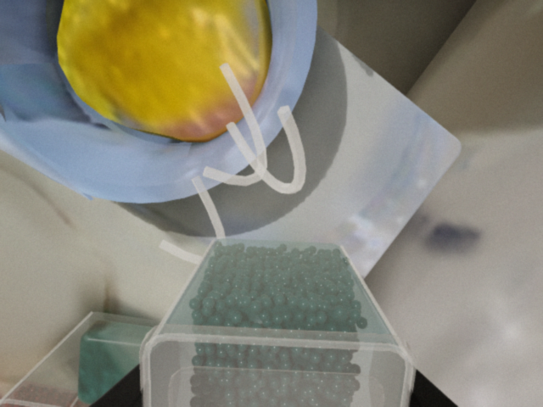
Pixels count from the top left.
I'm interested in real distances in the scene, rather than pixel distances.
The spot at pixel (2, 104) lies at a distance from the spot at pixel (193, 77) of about 6 centimeters.
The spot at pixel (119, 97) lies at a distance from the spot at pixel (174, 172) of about 4 centimeters.
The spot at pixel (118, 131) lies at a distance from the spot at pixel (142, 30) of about 4 centimeters.
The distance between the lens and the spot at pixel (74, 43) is 15 centimeters.
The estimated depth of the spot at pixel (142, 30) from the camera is 15 centimeters.
